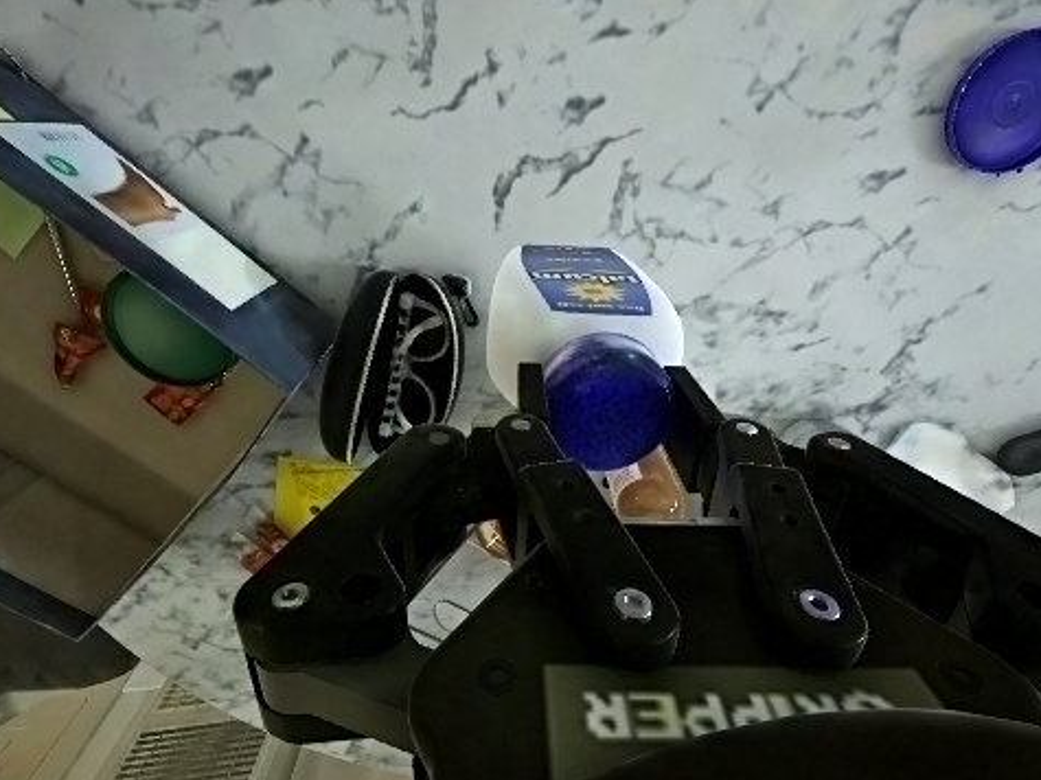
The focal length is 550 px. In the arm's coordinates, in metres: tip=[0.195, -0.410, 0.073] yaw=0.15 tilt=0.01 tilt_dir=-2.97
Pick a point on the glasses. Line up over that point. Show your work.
Glasses: at (406, 408)
Where the gripper would land: (565, 287)
Error right in the picture ≈ -0.112 m
Error up in the picture ≈ -0.143 m
Picture right, in the arm's axes = (cos(yaw), sin(yaw)) = (cos(0.15), sin(0.15)) = (0.989, 0.149)
Picture up, in the arm's axes = (-sin(yaw), cos(yaw)) = (-0.149, 0.989)
Move = error right · picture right + error up · picture up = -0.112 · (0.989, 0.149) + (-0.143) · (-0.149, 0.989) = (-0.089, -0.158) m
Goal = tip + move = (0.195, -0.410) + (-0.089, -0.158) = (0.106, -0.568) m
Distance to move = √((-0.089)² + (-0.158)²) = 0.181 m
Lined up already (within 0.02 m)? 0.181 ≥ 0.02, so no
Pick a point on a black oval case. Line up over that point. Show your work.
Black oval case: at (349, 358)
Where the gripper would land: (565, 287)
Error right in the picture ≈ -0.133 m
Error up in the picture ≈ -0.070 m
Picture right, in the arm's axes = (cos(yaw), sin(yaw)) = (cos(0.15), sin(0.15)) = (0.989, 0.149)
Picture up, in the arm's axes = (-sin(yaw), cos(yaw)) = (-0.149, 0.989)
Move = error right · picture right + error up · picture up = -0.133 · (0.989, 0.149) + (-0.070) · (-0.149, 0.989) = (-0.121, -0.089) m
Goal = tip + move = (0.195, -0.410) + (-0.121, -0.089) = (0.074, -0.499) m
Distance to move = √((-0.121)² + (-0.089)²) = 0.150 m
Lined up already (within 0.02 m)? 0.150 ≥ 0.02, so no
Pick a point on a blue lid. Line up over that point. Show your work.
Blue lid: at (998, 121)
Where the gripper would land: (565, 287)
Error right in the picture ≈ 0.304 m
Error up in the picture ≈ 0.086 m
Picture right, in the arm's axes = (cos(yaw), sin(yaw)) = (cos(0.15), sin(0.15)) = (0.989, 0.149)
Picture up, in the arm's axes = (-sin(yaw), cos(yaw)) = (-0.149, 0.989)
Move = error right · picture right + error up · picture up = 0.304 · (0.989, 0.149) + 0.086 · (-0.149, 0.989) = (0.288, 0.130) m
Goal = tip + move = (0.195, -0.410) + (0.288, 0.130) = (0.483, -0.280) m
Distance to move = √(0.288² + 0.130²) = 0.316 m
Lined up already (within 0.02 m)? 0.316 ≥ 0.02, so no
